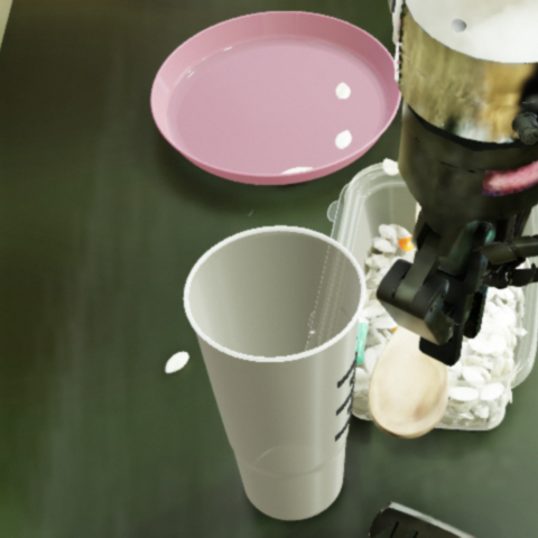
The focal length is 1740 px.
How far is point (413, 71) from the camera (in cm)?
74.9
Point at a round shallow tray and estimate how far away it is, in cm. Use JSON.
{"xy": [272, 77], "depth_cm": 131.4}
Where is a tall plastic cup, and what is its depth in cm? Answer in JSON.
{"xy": [283, 324], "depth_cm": 101.1}
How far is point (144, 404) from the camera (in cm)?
110.5
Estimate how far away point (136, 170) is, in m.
1.256
